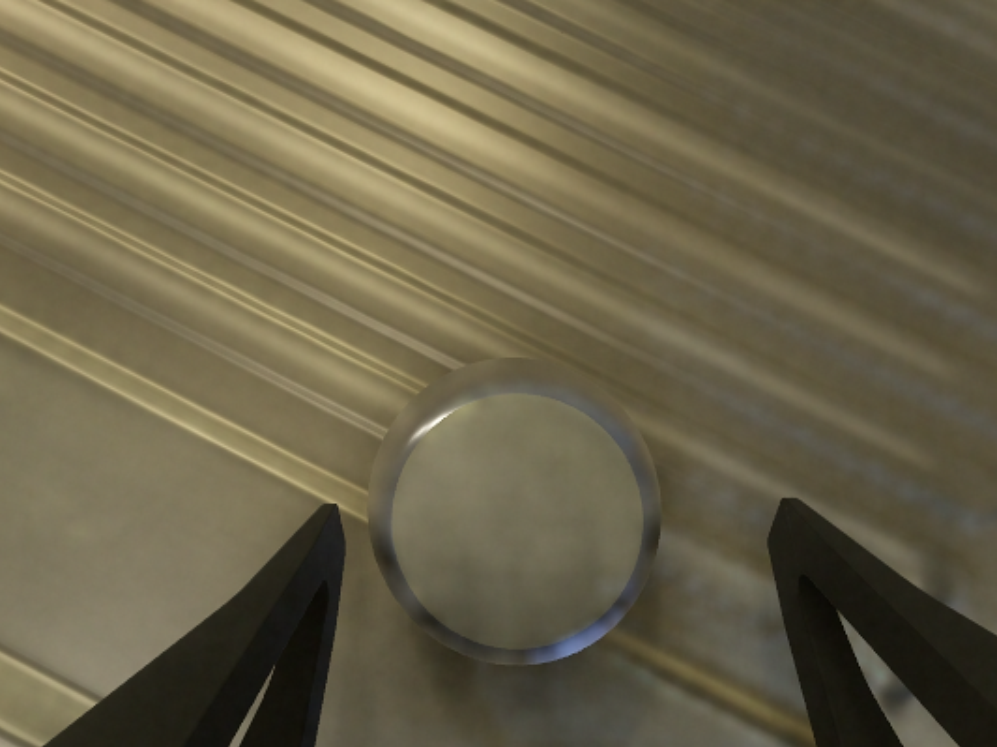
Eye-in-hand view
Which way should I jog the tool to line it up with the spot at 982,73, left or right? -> right
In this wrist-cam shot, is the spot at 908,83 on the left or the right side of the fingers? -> right
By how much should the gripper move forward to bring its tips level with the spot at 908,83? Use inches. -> 3.6
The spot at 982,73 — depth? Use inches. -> 7.0
